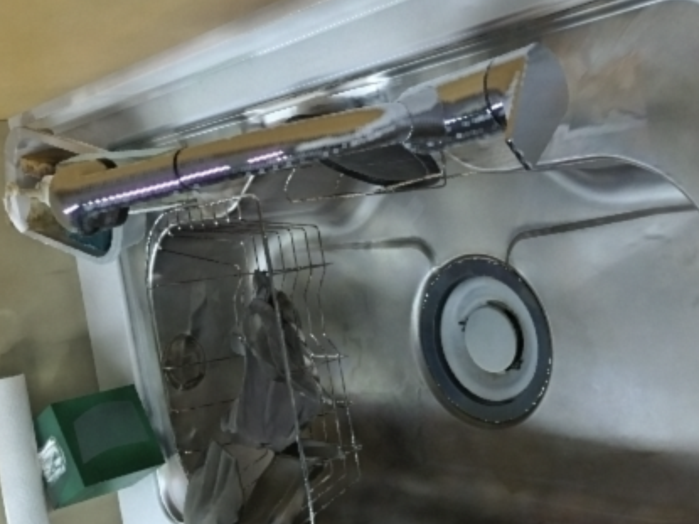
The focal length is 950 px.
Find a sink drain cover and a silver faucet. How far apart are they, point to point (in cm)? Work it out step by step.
Sink drain cover: at (472, 324), depth ≈ 109.2 cm
Silver faucet: at (437, 112), depth ≈ 66.6 cm
Offset in the image plane ≈ 16.0 cm
Depth offset = 109.2 − 66.6 = 42.6 cm
Straight-line distance = √(offset in the image plane² + depth offset²) = √(16.0² + 42.6²) = 45.5 cm
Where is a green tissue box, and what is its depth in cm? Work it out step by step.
Location: (115, 427)
Edges: (52, 457), (151, 426)
Span in the image = √((151 − 52)² + (457 − 426)²) = 104 px
Physical span ≈ 13.3 cm
Depth = focal length × physical span / span in the image = 950 × 13.3 / 104 = 121.5 cm
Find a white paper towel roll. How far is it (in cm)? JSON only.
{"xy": [29, 516], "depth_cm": 124.3}
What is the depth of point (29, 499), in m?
1.243
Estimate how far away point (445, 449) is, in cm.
113.1
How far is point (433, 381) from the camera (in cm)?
114.0
